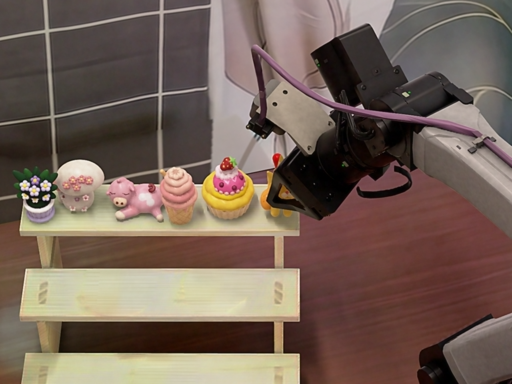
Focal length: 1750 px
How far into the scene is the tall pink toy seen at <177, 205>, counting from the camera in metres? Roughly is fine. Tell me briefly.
The distance from the camera to the tall pink toy seen at <177, 205> is 1.8 m.
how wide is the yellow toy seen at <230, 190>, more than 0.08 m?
No.
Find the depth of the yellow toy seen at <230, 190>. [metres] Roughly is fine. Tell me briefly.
Looking through the camera, the yellow toy seen at <230, 190> is about 1.8 m away.
